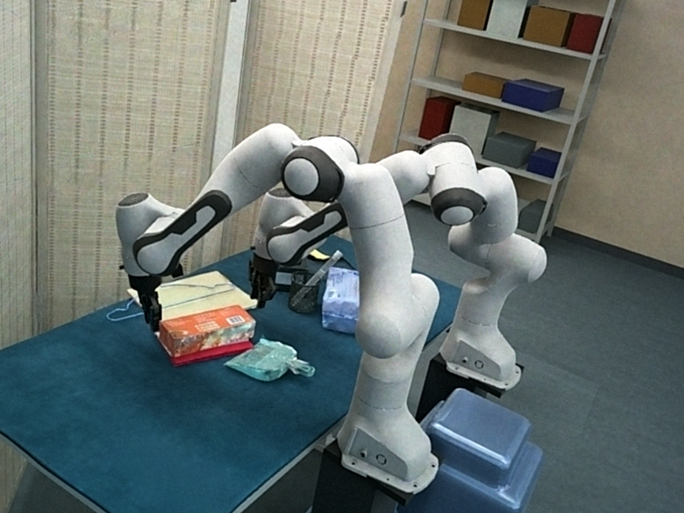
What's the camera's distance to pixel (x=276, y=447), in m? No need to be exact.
1.4 meters
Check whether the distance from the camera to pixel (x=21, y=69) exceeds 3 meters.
no
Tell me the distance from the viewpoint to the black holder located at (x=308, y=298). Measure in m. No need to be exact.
1.9 meters
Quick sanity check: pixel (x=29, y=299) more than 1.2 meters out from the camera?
yes
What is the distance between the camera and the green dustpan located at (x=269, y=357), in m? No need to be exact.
1.6 meters
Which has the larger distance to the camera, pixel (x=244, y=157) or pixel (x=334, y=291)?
pixel (x=334, y=291)
